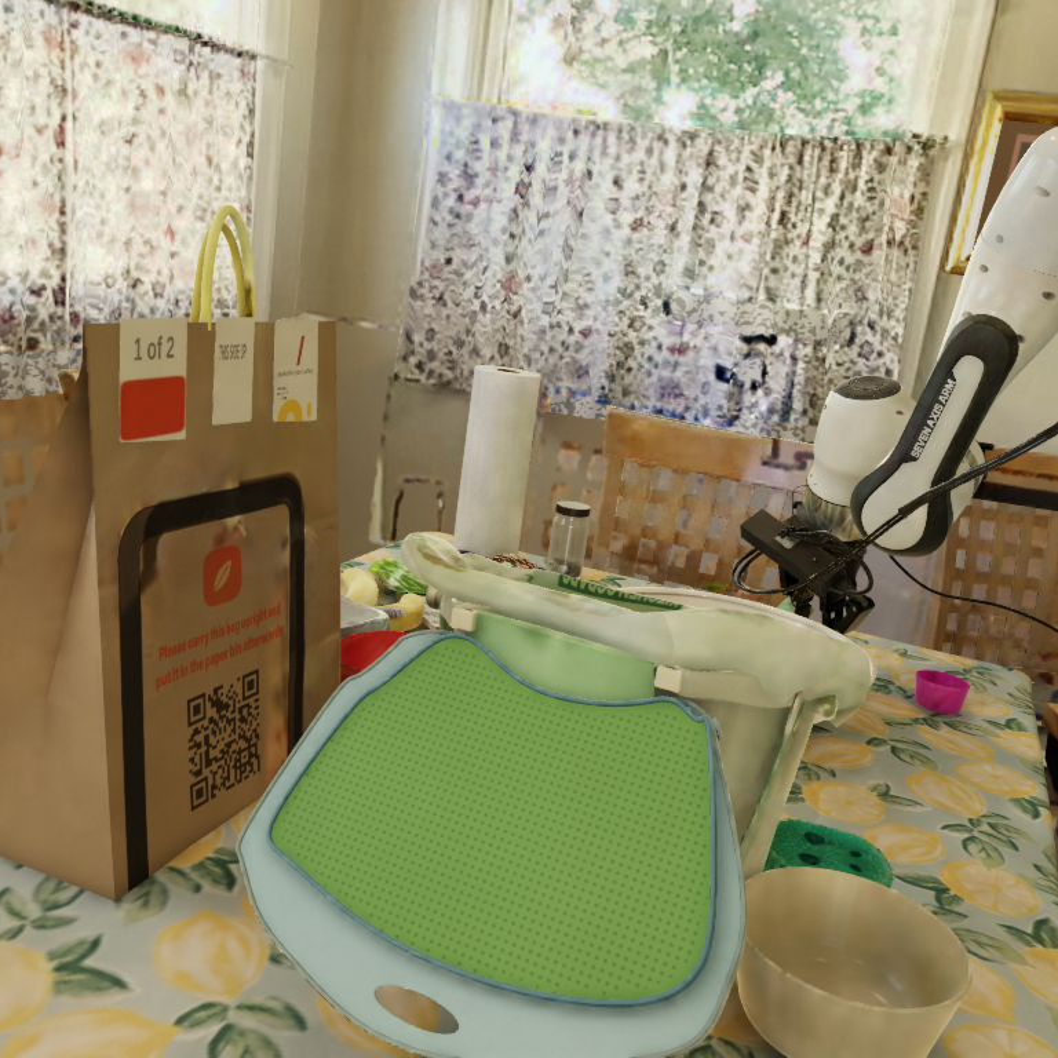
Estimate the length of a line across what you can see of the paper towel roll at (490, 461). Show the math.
True size ≈ 9.7 cm
Edge pixels: (462, 457), (528, 467)
Apparent size = √((528 - 462)² + (467 - 457)²) = 67 px
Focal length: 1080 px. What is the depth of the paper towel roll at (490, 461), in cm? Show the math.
Distance = focal length · true size / apparent size = 1080 · 9.7 / 67 = 156.4 cm
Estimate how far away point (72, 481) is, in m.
0.677
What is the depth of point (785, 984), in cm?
61.9
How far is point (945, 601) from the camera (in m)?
2.198
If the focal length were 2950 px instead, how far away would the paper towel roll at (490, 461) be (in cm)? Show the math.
Distance = focal length · true size / apparent size = 2950 · 9.7 / 67 = 427.1 cm
